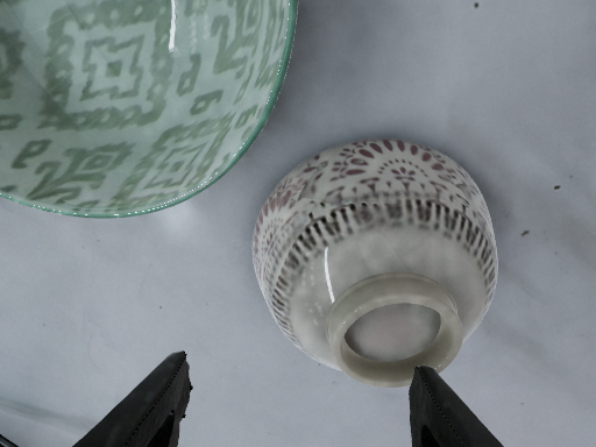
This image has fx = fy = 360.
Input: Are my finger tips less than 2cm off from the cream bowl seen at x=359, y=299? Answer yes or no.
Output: No
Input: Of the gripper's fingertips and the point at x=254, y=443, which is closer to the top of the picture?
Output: The gripper's fingertips
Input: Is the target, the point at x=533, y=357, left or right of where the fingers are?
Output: Right
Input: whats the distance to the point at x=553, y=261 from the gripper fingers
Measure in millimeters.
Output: Approximately 155mm
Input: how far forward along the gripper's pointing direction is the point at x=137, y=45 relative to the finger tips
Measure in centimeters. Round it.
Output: Approximately 7cm
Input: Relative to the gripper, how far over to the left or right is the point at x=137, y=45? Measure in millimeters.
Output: Left 59mm
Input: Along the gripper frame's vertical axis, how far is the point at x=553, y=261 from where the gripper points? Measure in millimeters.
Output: Down 22mm
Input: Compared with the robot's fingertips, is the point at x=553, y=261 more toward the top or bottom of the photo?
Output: Top
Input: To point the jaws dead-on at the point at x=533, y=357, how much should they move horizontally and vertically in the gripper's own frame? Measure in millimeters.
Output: Right 138mm; down 93mm
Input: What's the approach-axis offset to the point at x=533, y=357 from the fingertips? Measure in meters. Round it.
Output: Approximately 0.09m
